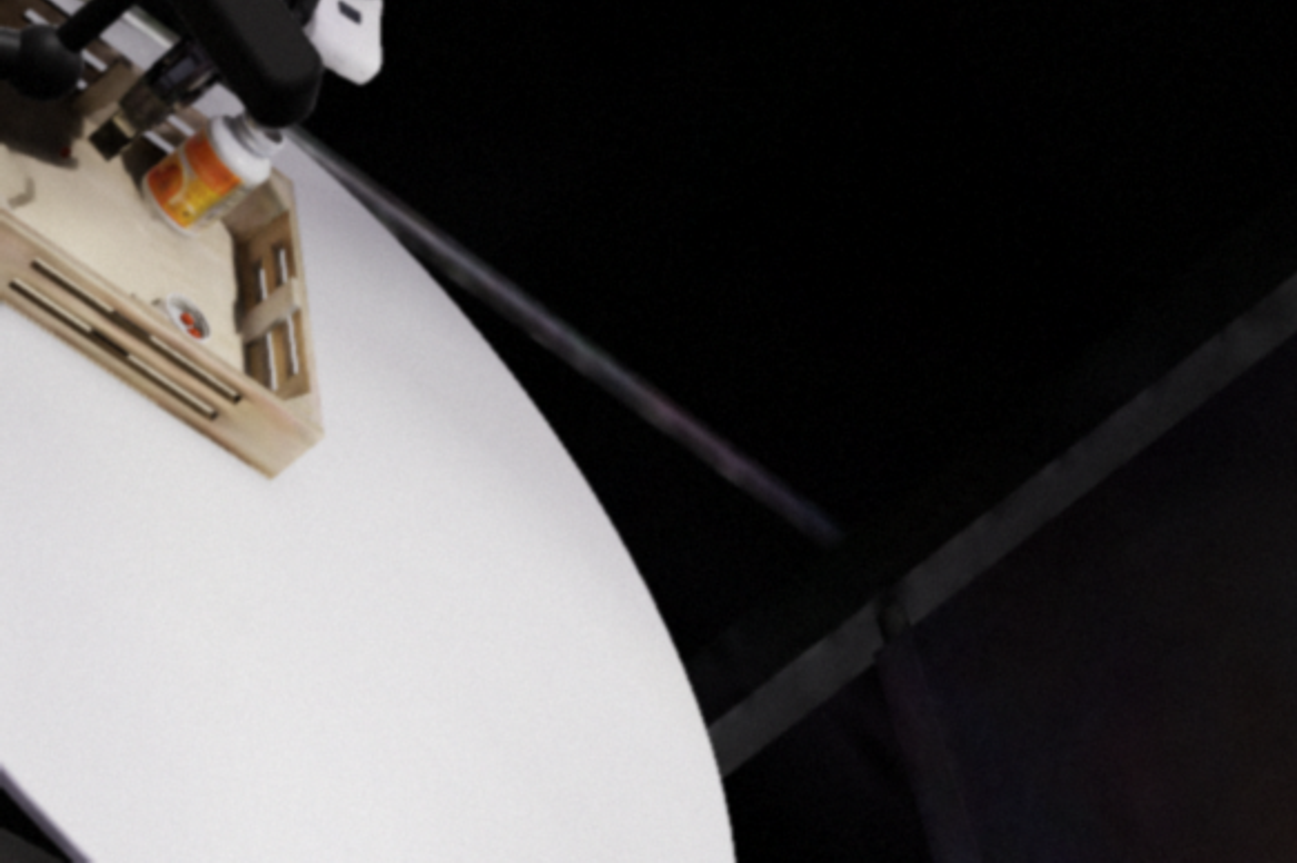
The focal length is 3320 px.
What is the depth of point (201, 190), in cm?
226.8
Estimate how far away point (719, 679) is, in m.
3.39
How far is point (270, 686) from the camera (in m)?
2.03
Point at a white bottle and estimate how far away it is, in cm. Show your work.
Pixel: (219, 165)
Opposite edges: (187, 138), (241, 200)
Size in the image = √((241 − 187)² + (200 − 138)²) = 82 px
Physical size ≈ 5.5 cm
Depth = focal length × physical size ÷ size in the image = 3320 × 5.5 ÷ 82 = 222.7 cm
